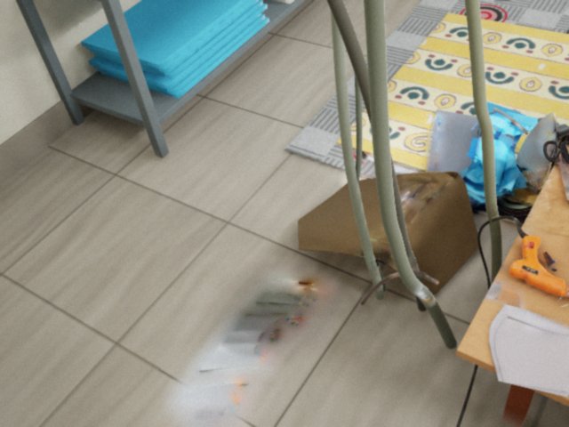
**Is the point at x=302, y=145 in front of the pale grey sheet at x=512, y=342, as seen from the camera? (Y/N)**
N

**How far apart, point to point, are the black handled scissors at x=564, y=165 and the point at x=302, y=145 in m? Leave out the unit.**
0.83

**Distance of the orange glue gun at x=540, y=275 from the lens in m? Leave out the unit.**
1.10

**camera to the black handled scissors at x=564, y=165 distance pls
Answer in m. Leave out the unit.**
1.31

**Which is the more distant of the point at x=272, y=284 and the point at x=546, y=92?**
point at x=546, y=92

